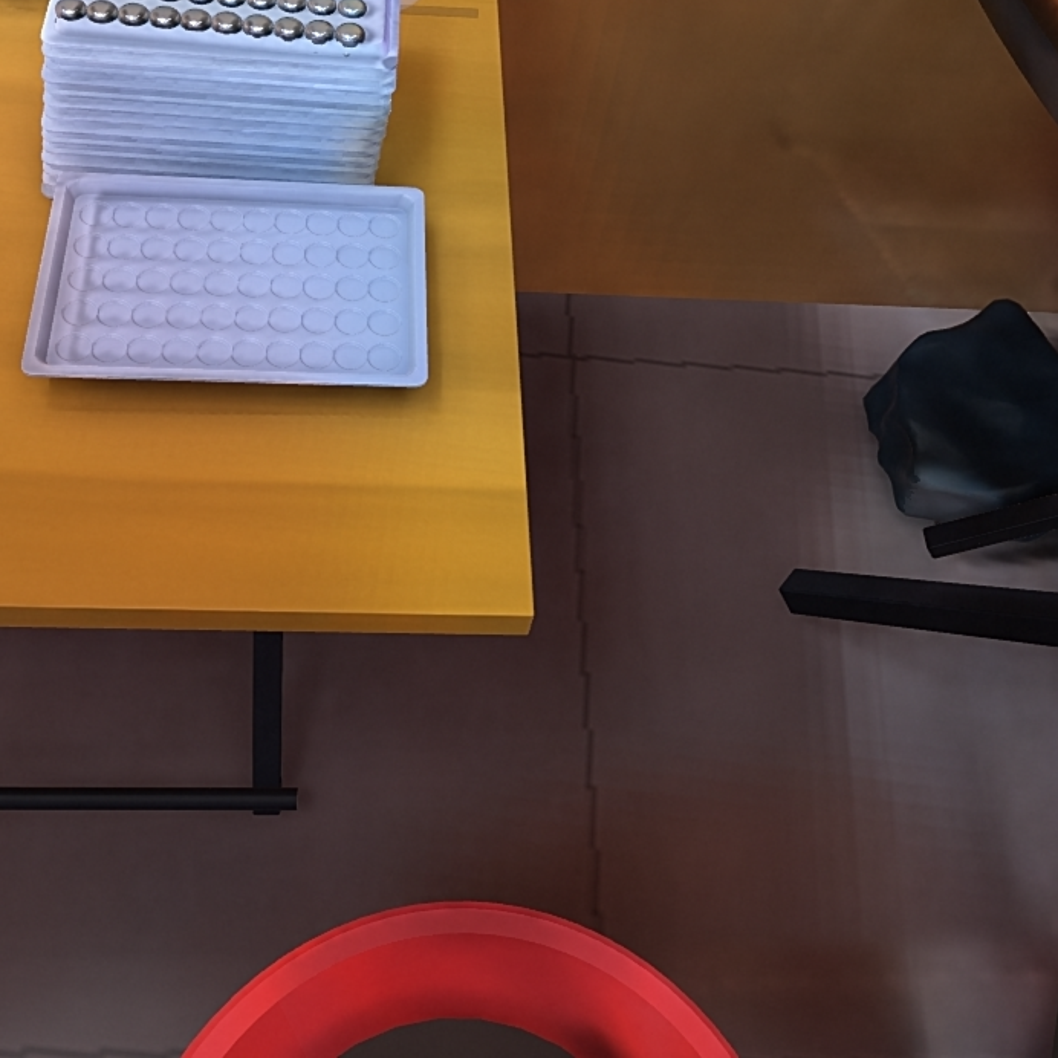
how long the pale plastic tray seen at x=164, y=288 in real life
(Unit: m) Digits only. 0.145
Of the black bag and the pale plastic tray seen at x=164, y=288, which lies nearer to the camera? pale plastic tray
